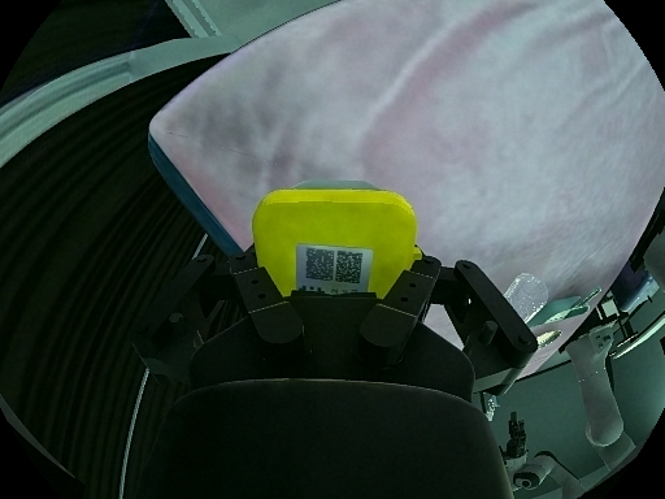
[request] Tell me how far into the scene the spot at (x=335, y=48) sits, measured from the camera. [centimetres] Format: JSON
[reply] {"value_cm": 13.7}
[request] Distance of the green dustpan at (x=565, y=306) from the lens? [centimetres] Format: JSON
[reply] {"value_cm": 33.8}
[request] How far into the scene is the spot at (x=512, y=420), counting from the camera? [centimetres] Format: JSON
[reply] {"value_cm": 60.9}
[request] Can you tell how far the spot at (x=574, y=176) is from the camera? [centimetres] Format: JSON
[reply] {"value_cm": 18.0}
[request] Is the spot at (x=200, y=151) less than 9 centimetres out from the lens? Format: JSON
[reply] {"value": false}
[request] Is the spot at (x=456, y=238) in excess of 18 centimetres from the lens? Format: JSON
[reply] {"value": true}
